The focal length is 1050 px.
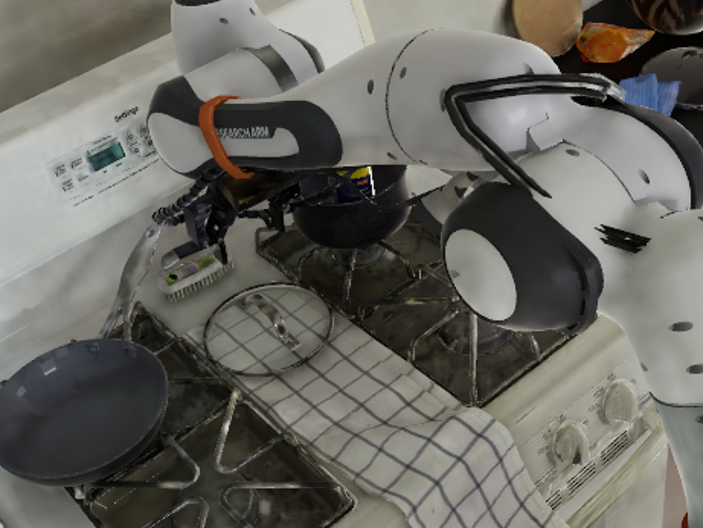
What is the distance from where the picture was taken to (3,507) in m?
1.16

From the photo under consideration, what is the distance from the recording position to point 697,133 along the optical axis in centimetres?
181.4

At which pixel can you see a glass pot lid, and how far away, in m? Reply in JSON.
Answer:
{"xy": [241, 324], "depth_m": 1.325}

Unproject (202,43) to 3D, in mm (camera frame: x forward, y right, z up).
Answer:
(1026, -146, 216)

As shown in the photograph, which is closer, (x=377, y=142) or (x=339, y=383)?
(x=377, y=142)

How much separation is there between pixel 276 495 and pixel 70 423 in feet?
0.83

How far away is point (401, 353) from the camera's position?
1.31 metres

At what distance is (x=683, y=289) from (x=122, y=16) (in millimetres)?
1066

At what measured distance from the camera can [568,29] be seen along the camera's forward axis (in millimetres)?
2071

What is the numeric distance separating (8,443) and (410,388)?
1.505ft

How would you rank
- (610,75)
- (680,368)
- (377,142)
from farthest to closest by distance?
(610,75) > (377,142) > (680,368)

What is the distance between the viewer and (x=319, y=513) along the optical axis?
1.14 metres

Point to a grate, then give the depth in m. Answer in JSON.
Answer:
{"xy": [366, 302], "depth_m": 1.302}

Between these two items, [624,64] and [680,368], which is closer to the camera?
[680,368]

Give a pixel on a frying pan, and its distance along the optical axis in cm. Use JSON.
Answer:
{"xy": [43, 435], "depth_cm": 120.1}

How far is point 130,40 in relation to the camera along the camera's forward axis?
5.000ft

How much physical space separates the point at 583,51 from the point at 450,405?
1.06m

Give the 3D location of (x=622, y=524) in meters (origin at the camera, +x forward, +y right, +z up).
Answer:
(1.448, 0.377, -0.361)

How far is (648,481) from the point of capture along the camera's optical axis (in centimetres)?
144.5

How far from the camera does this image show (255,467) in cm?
120.0
